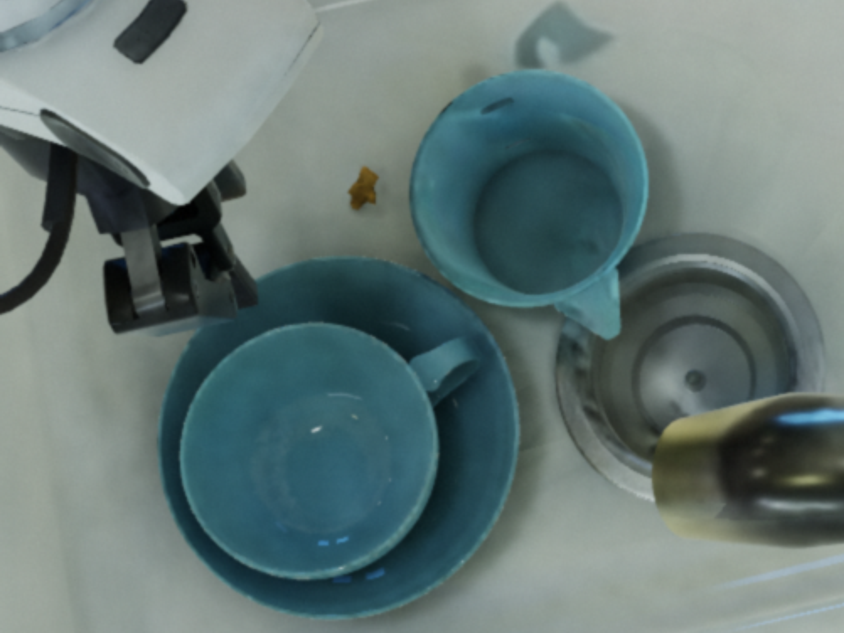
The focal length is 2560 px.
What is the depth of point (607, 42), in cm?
108.7
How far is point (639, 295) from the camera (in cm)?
107.9
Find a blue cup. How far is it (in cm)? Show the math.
Pixel: (282, 484)
Edges: (261, 572), (358, 330)
Size in pixels = √((358 − 261)² + (572 − 330)²) = 261 px
True size ≈ 10.2 cm
Distance = focal length × true size / size in pixels = 2560 × 10.2 / 261 = 100.0 cm
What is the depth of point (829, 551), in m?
1.03
